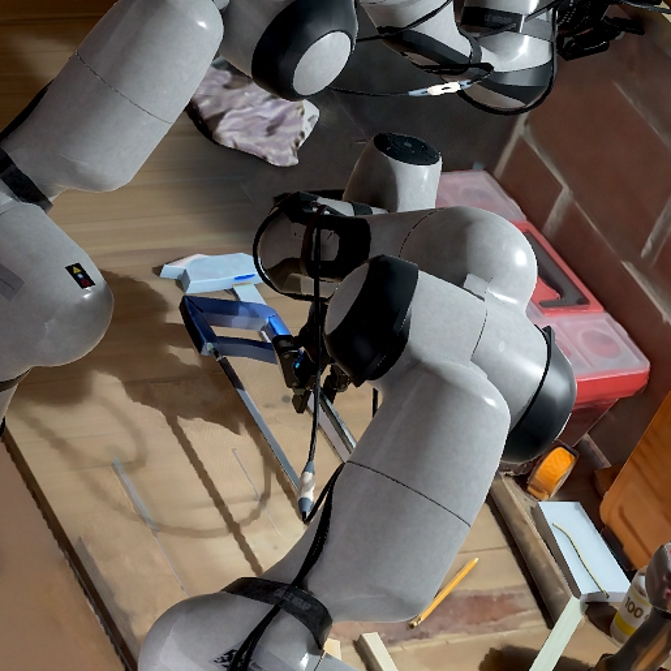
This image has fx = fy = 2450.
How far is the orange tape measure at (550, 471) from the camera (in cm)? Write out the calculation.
True size: about 7.0 cm
Opposite edges: (534, 496), (568, 445)
Apparent size = sqrt((568 - 534)^2 + (496 - 445)^2) = 61 px
Depth = focal length * true size / apparent size = 2450 * 7.0 / 61 = 281.1 cm
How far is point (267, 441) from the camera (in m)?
2.57
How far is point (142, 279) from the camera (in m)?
2.87
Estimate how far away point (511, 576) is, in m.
2.66
